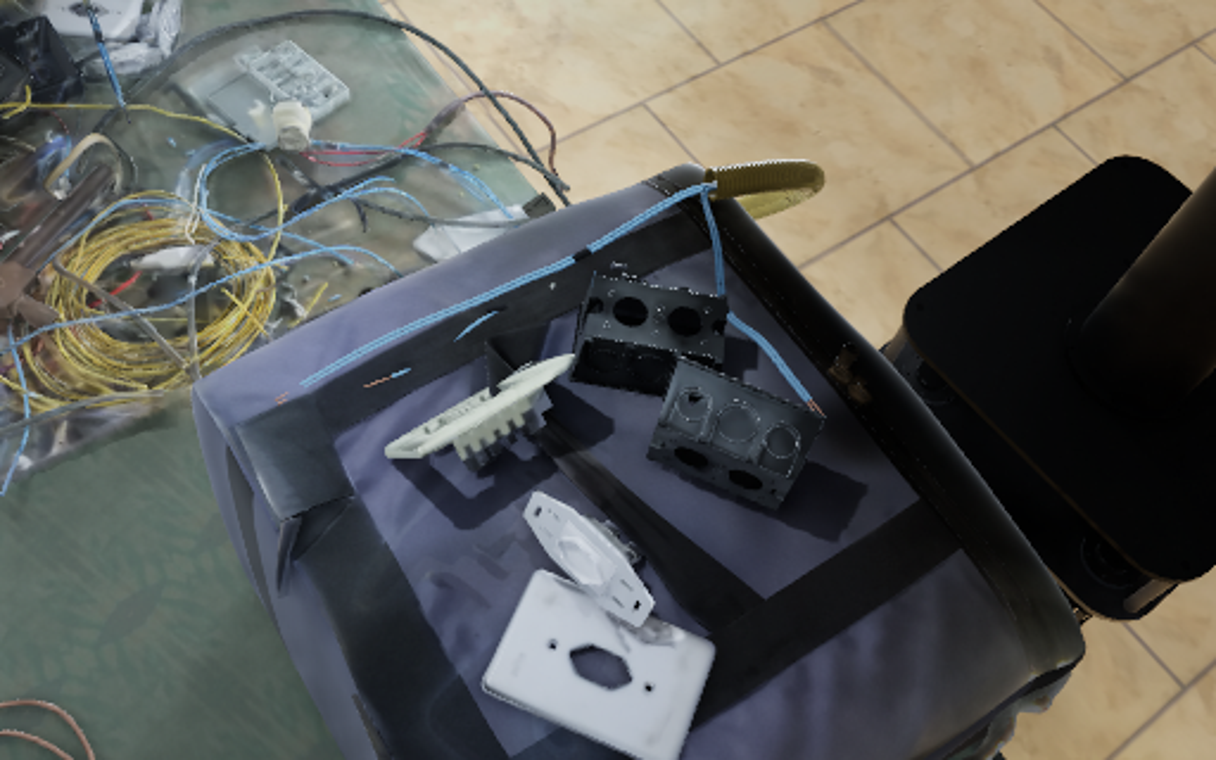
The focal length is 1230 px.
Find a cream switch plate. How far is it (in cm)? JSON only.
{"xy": [518, 390], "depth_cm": 73.2}
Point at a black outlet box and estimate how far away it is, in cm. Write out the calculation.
Position in the image: (613, 345)
Endpoints: (577, 325), (723, 350)
Size in the image = sqrt((723 - 577)^2 + (350 - 325)^2) = 148 px
Real size: about 10.0 cm
Depth = focal length * real size / size in the image = 1230 * 10.0 / 148 = 83.1 cm
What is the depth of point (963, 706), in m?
0.760
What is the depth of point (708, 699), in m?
0.713
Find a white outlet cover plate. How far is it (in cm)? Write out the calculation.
Position in the image: (575, 618)
Endpoints: (506, 628), (695, 709)
Size in the image = sqrt((695 - 506)^2 + (709 - 628)^2) = 206 px
Real size: about 11.9 cm
Depth = focal length * real size / size in the image = 1230 * 11.9 / 206 = 71.1 cm
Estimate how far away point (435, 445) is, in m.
0.705
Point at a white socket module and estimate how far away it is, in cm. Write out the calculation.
Position in the image: (606, 571)
Endpoints: (534, 491), (650, 607)
Size in the image = sqrt((650 - 534)^2 + (607 - 491)^2) = 164 px
Real size: about 9.9 cm
Depth = focal length * real size / size in the image = 1230 * 9.9 / 164 = 74.2 cm
